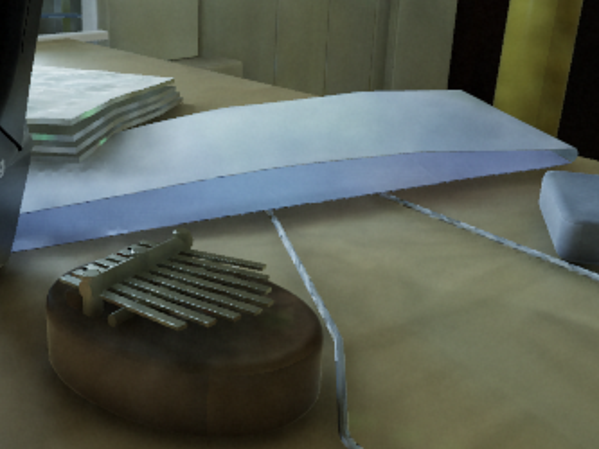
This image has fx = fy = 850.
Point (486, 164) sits 361mm from the camera.
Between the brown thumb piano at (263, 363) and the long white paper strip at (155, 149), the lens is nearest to the brown thumb piano.
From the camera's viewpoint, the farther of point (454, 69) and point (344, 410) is point (454, 69).
